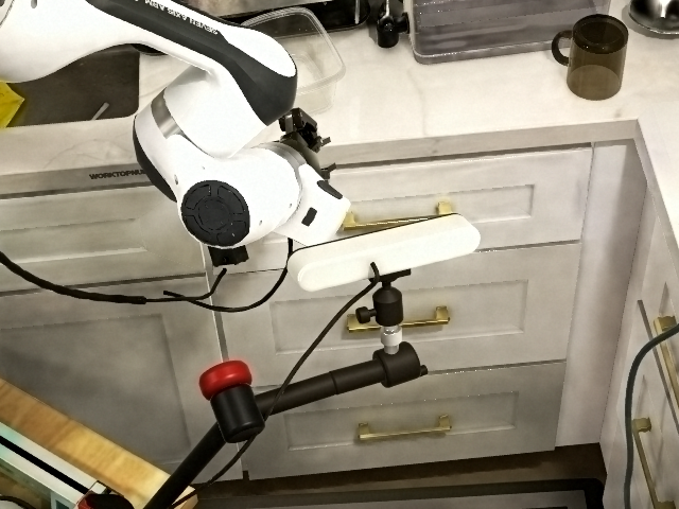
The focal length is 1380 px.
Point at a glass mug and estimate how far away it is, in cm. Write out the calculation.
Pixel: (590, 58)
Endpoints: (582, 98), (593, 15)
Apparent span = sqrt((593 - 582)^2 + (98 - 15)^2) = 84 px
Actual span: about 10.7 cm
Distance from the camera = focal length * actual span / apparent span = 1380 * 10.7 / 84 = 175.8 cm
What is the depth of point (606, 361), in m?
2.201
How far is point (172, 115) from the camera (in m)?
1.353
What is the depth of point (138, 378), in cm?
212.4
